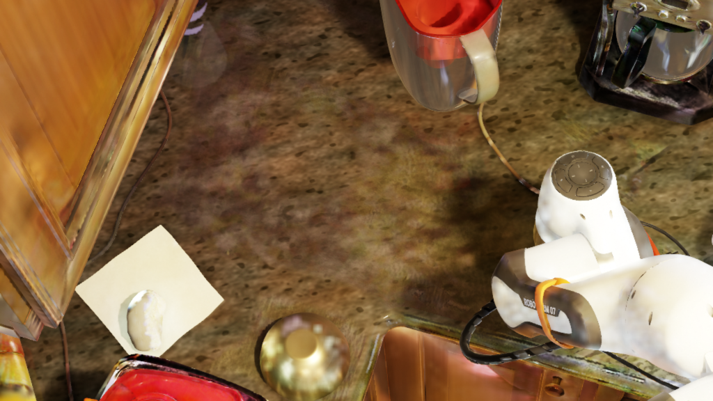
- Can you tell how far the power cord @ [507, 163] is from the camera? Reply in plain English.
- The camera is separated from the power cord @ [507, 163] by 211 cm.
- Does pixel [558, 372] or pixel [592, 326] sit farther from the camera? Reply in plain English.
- From the camera's viewpoint, the farther of pixel [558, 372] and pixel [592, 326] is pixel [558, 372].
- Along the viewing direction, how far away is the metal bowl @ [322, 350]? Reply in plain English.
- In camera coordinates, the metal bowl @ [322, 350] has a depth of 195 cm.
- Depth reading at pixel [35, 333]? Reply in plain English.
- Seen from the camera, pixel [35, 333] lies at a depth of 149 cm.
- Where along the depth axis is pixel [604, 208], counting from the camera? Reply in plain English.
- Pixel [604, 208] appears at a camera distance of 167 cm.
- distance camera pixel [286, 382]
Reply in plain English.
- From where the picture was taken, pixel [286, 382] is about 196 cm away.
